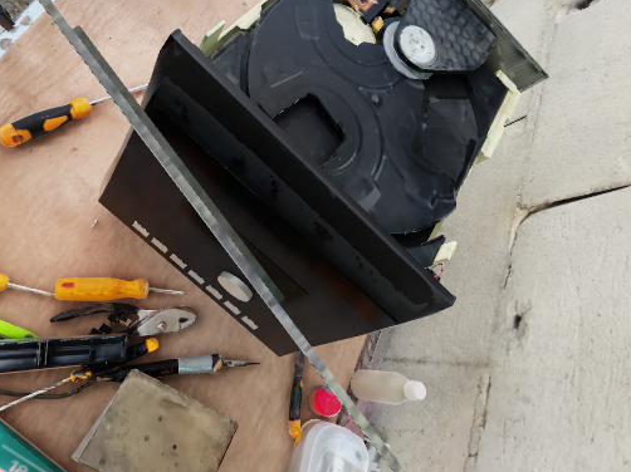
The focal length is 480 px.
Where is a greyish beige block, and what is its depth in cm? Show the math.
Location: (162, 419)
Edges: (101, 413), (217, 471)
Apparent size = sqrt((217 - 101)^2 + (471 - 413)^2) = 130 px
Physical size ≈ 12.5 cm
Distance from the camera = focal length * physical size / apparent size = 480 * 12.5 / 130 = 46.2 cm
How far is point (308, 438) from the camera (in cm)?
54.8
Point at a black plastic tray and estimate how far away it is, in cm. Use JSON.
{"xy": [74, 350], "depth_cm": 49.2}
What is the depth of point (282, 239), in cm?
36.4
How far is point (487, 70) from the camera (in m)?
0.516
